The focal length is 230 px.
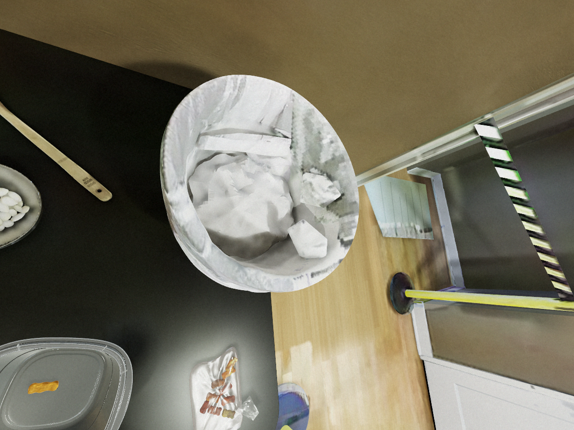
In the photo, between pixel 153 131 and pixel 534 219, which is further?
pixel 534 219

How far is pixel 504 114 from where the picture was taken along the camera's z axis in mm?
744

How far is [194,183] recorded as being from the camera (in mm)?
349

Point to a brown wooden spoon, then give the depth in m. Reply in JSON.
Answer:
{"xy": [84, 177], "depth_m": 0.408}

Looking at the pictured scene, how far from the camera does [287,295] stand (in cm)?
134.7

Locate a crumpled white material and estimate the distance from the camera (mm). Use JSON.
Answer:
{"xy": [246, 196], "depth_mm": 367}

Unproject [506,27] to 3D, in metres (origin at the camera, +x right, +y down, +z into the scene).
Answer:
(0.439, -0.376, 0.460)

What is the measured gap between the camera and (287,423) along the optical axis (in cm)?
113.9

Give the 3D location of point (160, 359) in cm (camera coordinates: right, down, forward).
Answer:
(-22.3, 25.5, 41.0)

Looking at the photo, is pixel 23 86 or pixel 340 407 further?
pixel 340 407

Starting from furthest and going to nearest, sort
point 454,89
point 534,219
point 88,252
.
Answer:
point 534,219 > point 454,89 > point 88,252

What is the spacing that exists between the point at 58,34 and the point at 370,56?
0.58m

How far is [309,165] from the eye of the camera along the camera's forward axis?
1.324ft

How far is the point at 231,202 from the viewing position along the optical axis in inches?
14.21

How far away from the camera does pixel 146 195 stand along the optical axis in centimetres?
45.7

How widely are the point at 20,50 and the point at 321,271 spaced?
614 mm

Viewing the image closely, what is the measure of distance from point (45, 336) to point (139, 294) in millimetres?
121

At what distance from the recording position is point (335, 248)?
0.33 meters

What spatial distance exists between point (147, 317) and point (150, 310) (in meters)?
0.01
